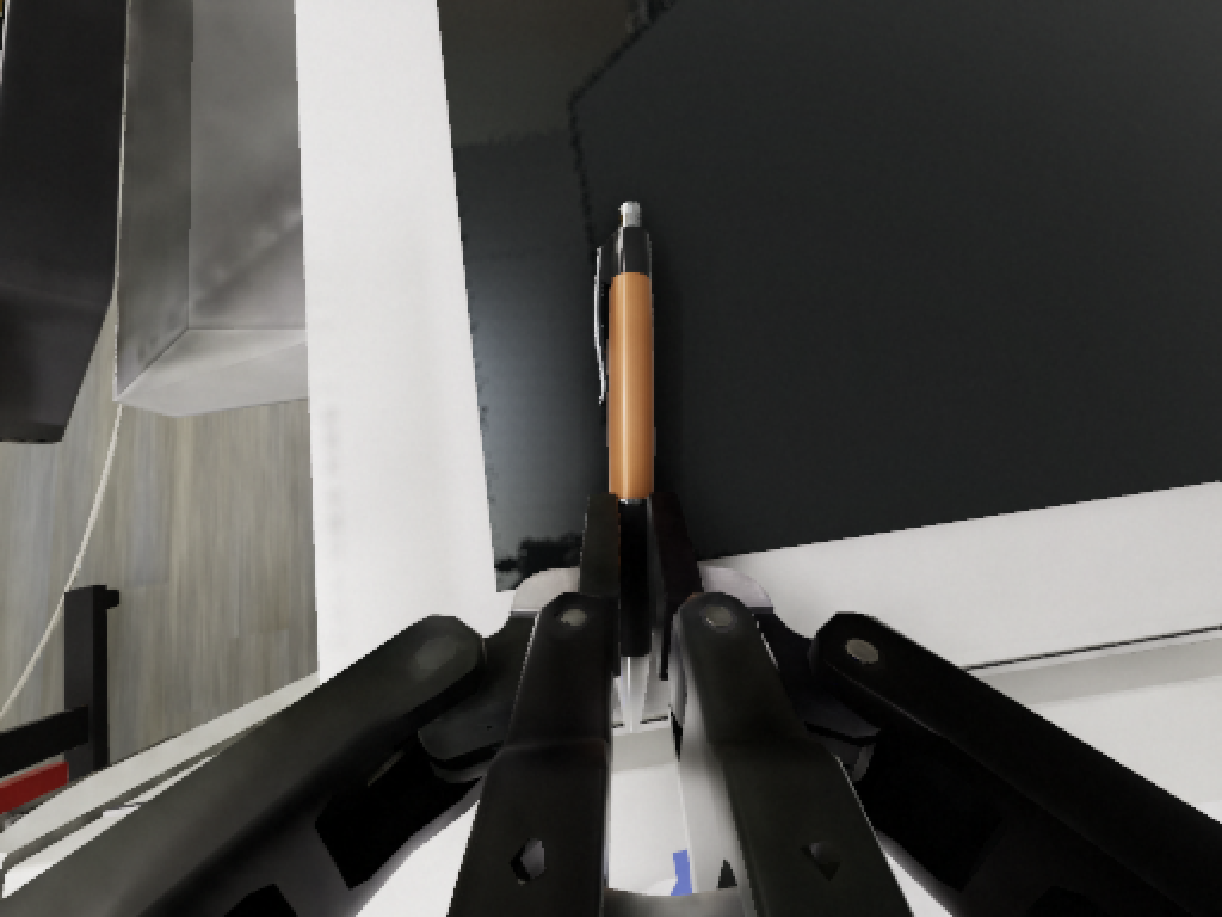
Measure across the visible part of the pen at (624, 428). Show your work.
True size: about 13.8 cm
Edges: (624, 203), (624, 723)
Apparent size = 723 - 203 = 520 px
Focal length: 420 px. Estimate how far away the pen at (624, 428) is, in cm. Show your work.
Distance = focal length * true size / apparent size = 420 * 13.8 / 520 = 11.1 cm
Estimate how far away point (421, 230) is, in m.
0.14
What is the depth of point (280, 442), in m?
1.16
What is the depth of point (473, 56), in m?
0.15
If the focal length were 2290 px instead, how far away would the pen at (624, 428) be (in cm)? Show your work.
Distance = focal length * true size / apparent size = 2290 * 13.8 / 520 = 60.8 cm
